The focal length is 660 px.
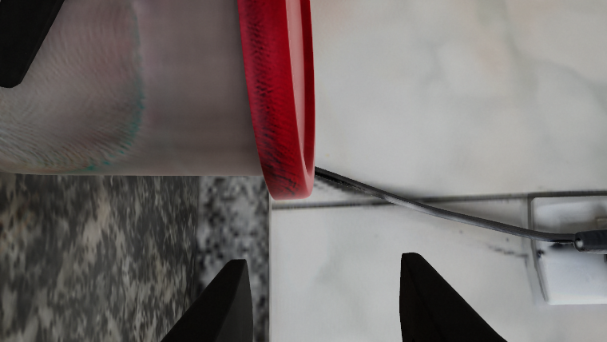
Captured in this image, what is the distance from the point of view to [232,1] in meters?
0.145

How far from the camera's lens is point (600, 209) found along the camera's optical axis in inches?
19.37

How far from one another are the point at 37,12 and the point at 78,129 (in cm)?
3.2

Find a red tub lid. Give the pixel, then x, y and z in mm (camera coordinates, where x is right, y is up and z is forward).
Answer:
(274,1), at (-6, 36, 138)

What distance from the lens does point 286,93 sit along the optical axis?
0.478 feet

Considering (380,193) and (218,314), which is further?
(380,193)

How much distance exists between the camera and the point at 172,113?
6.26 inches

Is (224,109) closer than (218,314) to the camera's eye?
No

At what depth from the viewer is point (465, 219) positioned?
0.482 metres

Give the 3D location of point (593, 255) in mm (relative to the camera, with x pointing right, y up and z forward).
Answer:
(214, -62, 479)

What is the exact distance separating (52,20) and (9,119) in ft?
0.100

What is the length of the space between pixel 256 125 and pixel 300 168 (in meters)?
0.019

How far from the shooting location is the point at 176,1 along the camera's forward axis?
0.482 ft

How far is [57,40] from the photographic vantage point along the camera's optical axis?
0.153 m

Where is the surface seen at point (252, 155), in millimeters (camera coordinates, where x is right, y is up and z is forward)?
(-13, 4, 169)

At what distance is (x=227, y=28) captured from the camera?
0.147 metres

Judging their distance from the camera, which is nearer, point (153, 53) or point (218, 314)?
point (218, 314)

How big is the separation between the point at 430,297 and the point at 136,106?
94mm
